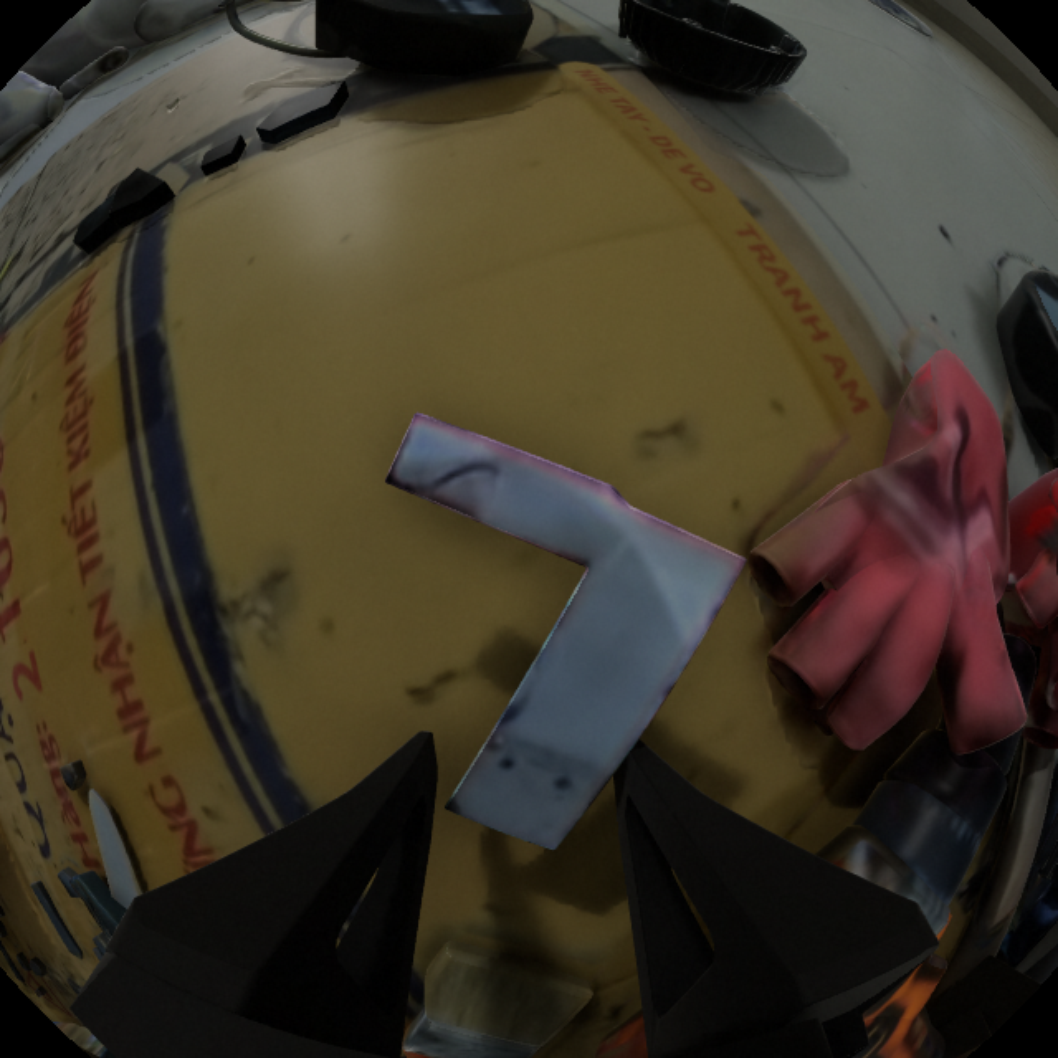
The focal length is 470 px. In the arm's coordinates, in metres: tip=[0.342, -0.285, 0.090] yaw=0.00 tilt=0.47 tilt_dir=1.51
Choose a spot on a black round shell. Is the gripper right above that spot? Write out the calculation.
Black round shell: at (748, 47)
Where the gripper would land: (523, 728)
Gap right in the image: about 0.123 m
Gap up in the image: about 0.329 m
Image right, in the arm's axes = (cos(yaw), sin(yaw)) = (cos(0.00), sin(0.00)) = (1.000, 0.000)
Image up, in the arm's axes = (-sin(yaw), cos(yaw)) = (0.000, 1.000)
Move = gap right * image right + gap up * image up = 0.123 * (1.000, 0.000) + 0.329 * (0.000, 1.000) = (0.123, 0.329) m
New position = tip + move = (0.342, -0.285) + (0.123, 0.329) = (0.465, 0.044) m
Distance to move = sqrt(0.123^2 + 0.329^2) = 0.351 m
Lined up (within 0.02 m)? 0.351 >= 0.02, so no
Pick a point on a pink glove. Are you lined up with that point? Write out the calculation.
Pink glove: at (900, 571)
Where the gripper would land: (523, 728)
Gap right in the image: about 0.110 m
Gap up in the image: about 0.040 m
Image right, in the arm's axes = (cos(yaw), sin(yaw)) = (cos(0.00), sin(0.00)) = (1.000, 0.000)
Image up, in the arm's axes = (-sin(yaw), cos(yaw)) = (0.000, 1.000)
Move = gap right * image right + gap up * image up = 0.110 * (1.000, 0.000) + 0.040 * (0.000, 1.000) = (0.110, 0.040) m
New position = tip + move = (0.342, -0.285) + (0.110, 0.040) = (0.452, -0.245) m
Distance to move = sqrt(0.110^2 + 0.040^2) = 0.117 m
Lined up (within 0.02 m)? 0.117 >= 0.02, so no
